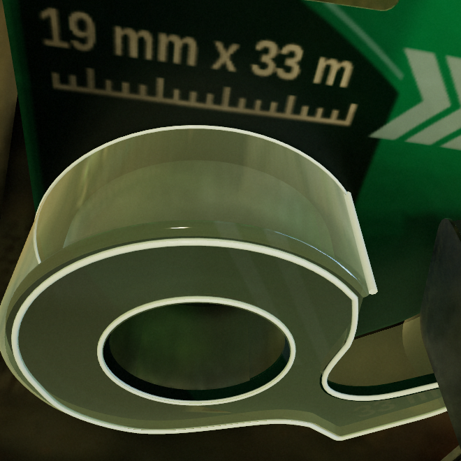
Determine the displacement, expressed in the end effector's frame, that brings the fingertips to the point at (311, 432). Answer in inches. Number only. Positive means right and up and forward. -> +0.9, -2.6, +0.5
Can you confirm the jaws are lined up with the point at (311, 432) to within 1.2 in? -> nope
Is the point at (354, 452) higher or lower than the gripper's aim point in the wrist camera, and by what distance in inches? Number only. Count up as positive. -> -2.6
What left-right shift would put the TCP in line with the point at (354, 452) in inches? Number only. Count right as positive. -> +1.3
